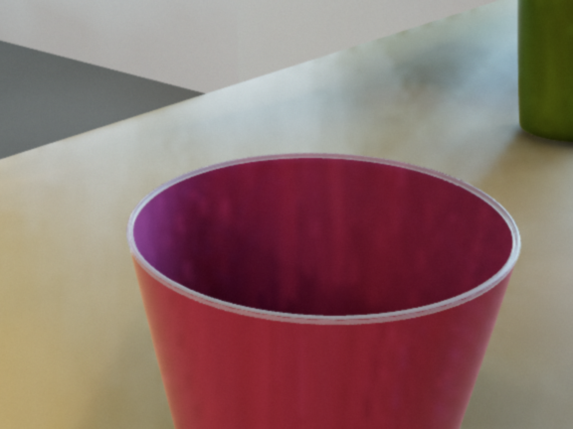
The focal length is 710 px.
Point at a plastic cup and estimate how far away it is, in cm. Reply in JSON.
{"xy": [343, 311], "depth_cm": 19.2}
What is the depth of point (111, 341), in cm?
26.0
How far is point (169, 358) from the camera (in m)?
0.139
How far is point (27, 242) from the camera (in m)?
0.337
